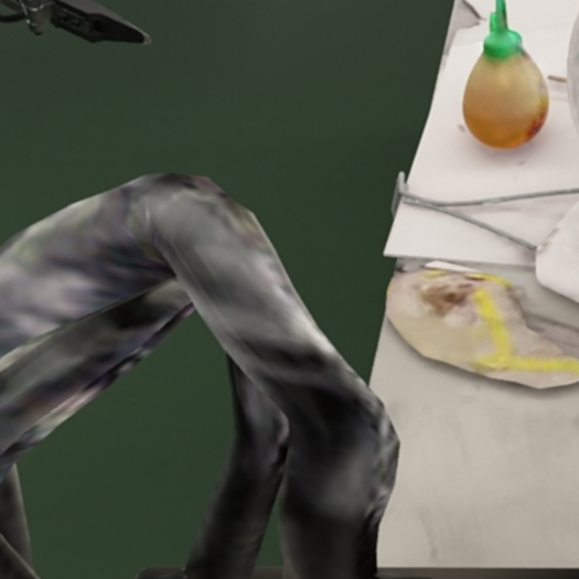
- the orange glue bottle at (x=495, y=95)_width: 61 millimeters
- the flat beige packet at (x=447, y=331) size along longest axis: 114 millimeters
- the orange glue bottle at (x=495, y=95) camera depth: 652 millimeters
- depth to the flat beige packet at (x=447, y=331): 546 millimeters
